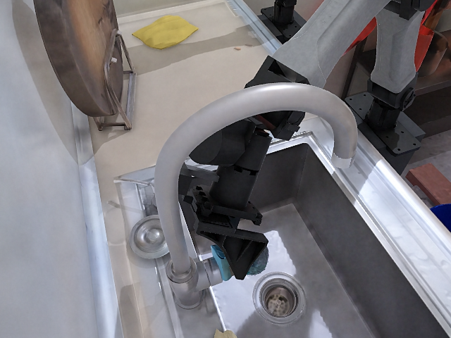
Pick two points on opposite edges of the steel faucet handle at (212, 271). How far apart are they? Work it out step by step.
Real span ~ 4.0 cm
Edge pixels: (208, 257), (217, 284)
Span in the image = sqrt((217 - 208)**2 + (284 - 257)**2) = 28 px
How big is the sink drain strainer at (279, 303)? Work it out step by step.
Real span ~ 7.0 cm
Edge pixels: (267, 291), (289, 312)
Span in the image = sqrt((289 - 267)**2 + (312 - 291)**2) = 30 px
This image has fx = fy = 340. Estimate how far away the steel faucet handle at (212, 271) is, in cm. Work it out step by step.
Distance = focal length * real span / span in the image = 340 * 4.0 / 28 = 48.6 cm
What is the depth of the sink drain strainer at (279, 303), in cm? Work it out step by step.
Distance = focal length * real span / span in the image = 340 * 7.0 / 30 = 79.3 cm
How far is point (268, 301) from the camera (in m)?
0.80
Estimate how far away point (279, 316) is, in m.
0.74
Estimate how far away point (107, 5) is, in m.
0.79
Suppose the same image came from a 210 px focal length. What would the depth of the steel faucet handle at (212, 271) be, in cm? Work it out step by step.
Distance = focal length * real span / span in the image = 210 * 4.0 / 28 = 30.0 cm
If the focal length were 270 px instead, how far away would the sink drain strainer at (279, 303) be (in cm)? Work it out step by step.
Distance = focal length * real span / span in the image = 270 * 7.0 / 30 = 63.0 cm
